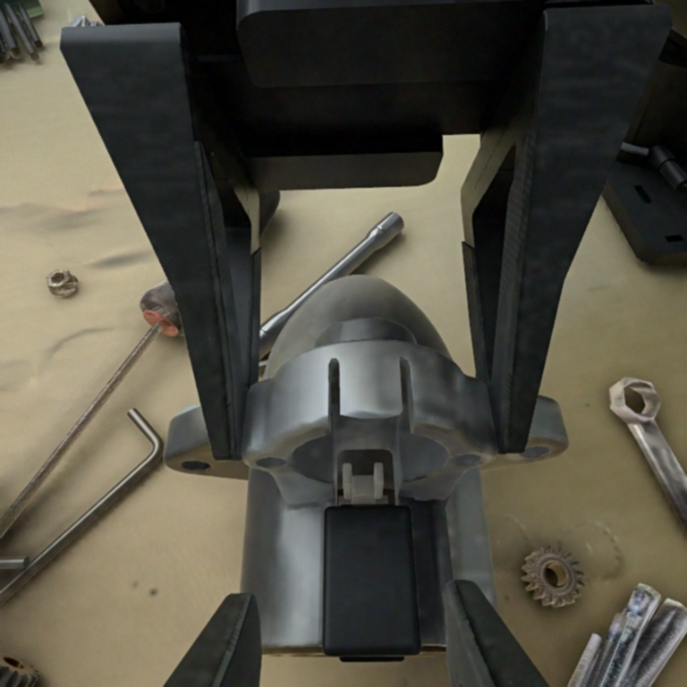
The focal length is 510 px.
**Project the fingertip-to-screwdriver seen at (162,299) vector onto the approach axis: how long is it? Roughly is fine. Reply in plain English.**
Around 7 in to go.

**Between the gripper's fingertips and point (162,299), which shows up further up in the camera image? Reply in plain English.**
Point (162,299) is further up in the camera image.

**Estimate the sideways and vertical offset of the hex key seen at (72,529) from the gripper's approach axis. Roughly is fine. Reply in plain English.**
In the gripper frame, pointing the fingers straight at the hex key seen at (72,529) calls for a shift of 4 in to the left and 3 in down.

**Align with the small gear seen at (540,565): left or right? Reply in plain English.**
Hmm, right.

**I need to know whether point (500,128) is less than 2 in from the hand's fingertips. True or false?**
False

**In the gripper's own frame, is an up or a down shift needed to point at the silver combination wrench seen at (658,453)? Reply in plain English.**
To aim directly at the silver combination wrench seen at (658,453), the end effector must shift, in its own frame, down.

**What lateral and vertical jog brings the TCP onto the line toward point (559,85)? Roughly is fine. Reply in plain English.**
1 in to the right and 3 in up in the gripper's frame.

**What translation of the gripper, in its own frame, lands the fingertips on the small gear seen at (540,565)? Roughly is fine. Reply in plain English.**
Using the gripper's own axes, the move from the fingertips to the small gear seen at (540,565) is 3 in to the right, 3 in down and 3 in forward.

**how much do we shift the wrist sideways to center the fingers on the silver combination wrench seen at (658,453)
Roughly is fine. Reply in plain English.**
Something like 5 in to the right.

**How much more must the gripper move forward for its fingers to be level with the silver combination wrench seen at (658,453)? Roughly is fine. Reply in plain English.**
The silver combination wrench seen at (658,453) is 5 in ahead.

